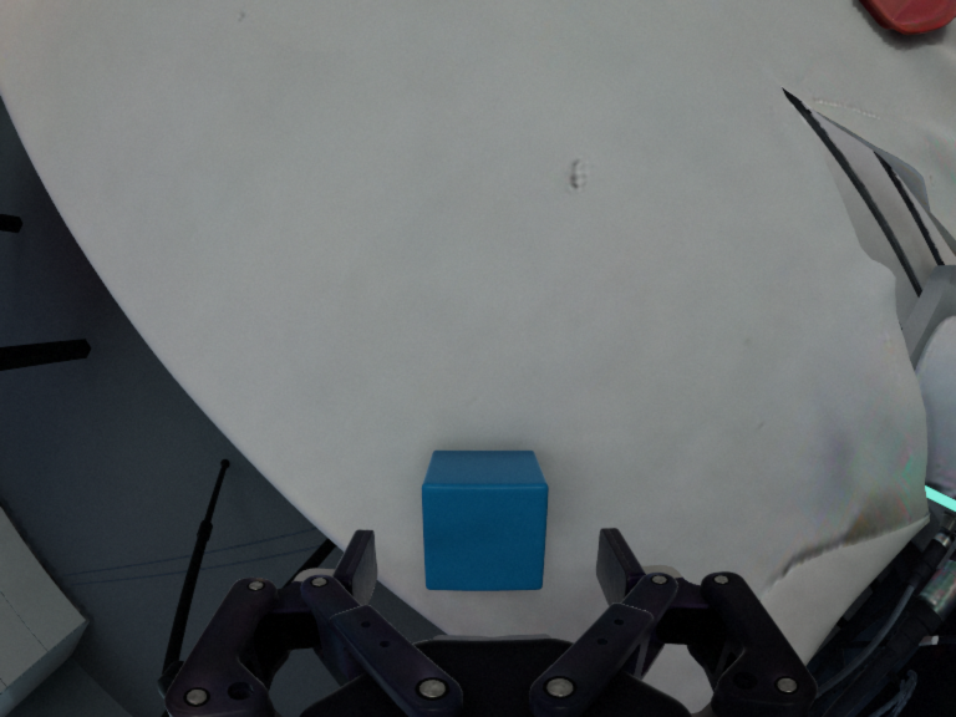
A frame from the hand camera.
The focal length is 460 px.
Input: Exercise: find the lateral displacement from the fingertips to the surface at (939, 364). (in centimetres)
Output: 28.4 cm right
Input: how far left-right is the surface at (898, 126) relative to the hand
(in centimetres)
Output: 30.0 cm right
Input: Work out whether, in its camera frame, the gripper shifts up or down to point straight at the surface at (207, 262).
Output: up
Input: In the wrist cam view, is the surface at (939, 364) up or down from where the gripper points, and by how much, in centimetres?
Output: 6.9 cm up
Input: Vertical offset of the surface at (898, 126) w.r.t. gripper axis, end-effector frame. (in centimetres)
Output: 23.8 cm up
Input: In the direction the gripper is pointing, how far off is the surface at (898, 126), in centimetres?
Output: 4.8 cm
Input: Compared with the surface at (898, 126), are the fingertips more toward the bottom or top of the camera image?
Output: bottom
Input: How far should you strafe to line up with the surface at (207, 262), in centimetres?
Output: 14.8 cm left
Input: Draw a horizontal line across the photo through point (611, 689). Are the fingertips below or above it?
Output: above
